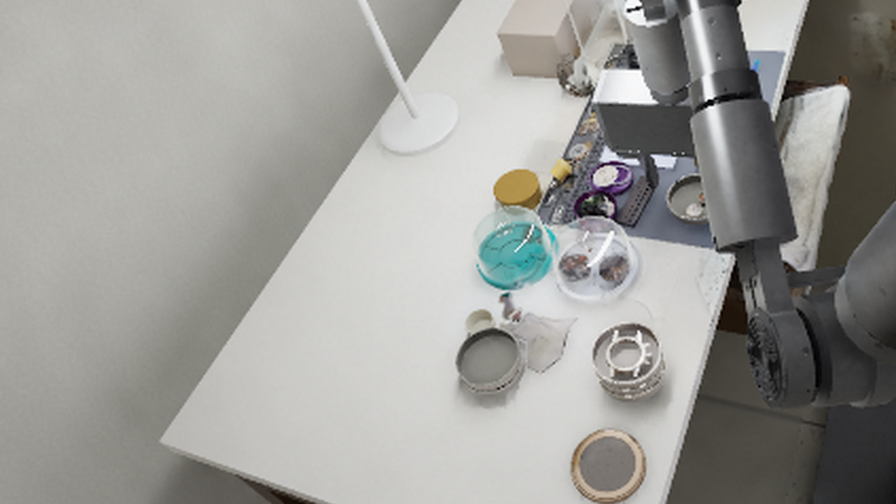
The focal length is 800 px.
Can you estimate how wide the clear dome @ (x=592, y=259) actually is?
I'd estimate 8.6 cm.

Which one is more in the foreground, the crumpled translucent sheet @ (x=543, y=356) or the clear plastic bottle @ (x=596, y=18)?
The nearer one is the crumpled translucent sheet.

